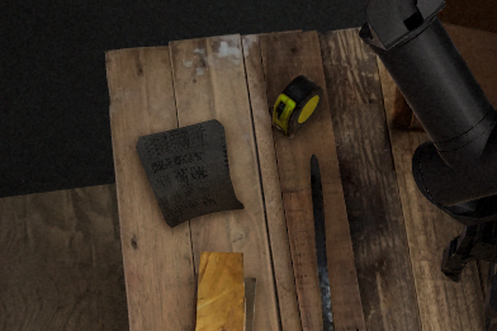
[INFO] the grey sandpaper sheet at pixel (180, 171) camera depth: 6.7 ft
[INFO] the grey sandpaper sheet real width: 0.4 ft
